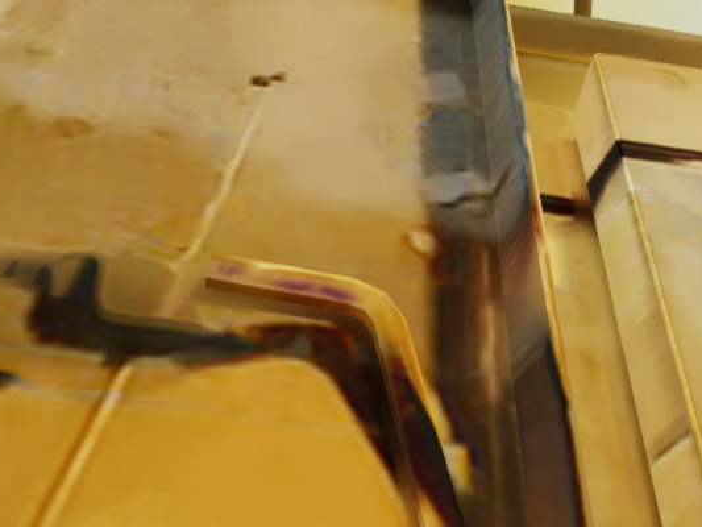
- Please tell me the depth of pixel (333,381) as seen from the camera. Answer in cm.
- 22.9 centimeters
- From this vantage point, how far off is pixel (447,245) in cm?
- 26.8 centimeters
- How far does the hex key at pixel (240,277) lie from the point of view of this shot in cm?
- 23.7 centimeters
